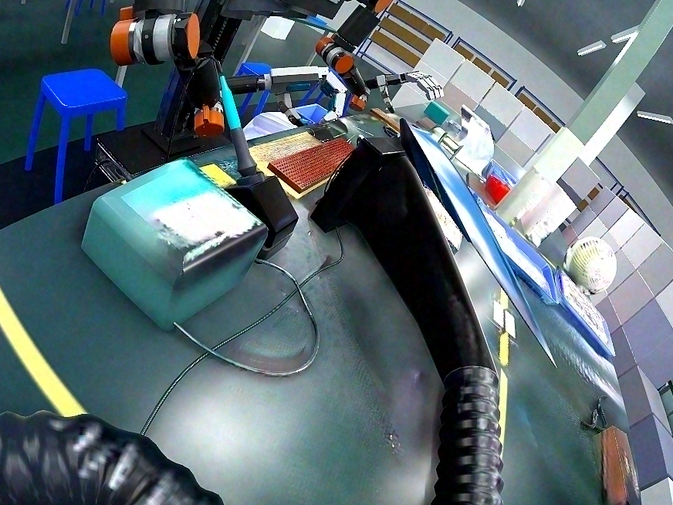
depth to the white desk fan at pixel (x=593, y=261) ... 1.177 meters
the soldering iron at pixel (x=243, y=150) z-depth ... 0.400 meters
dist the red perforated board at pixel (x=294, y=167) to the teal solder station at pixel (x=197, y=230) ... 0.348 meters
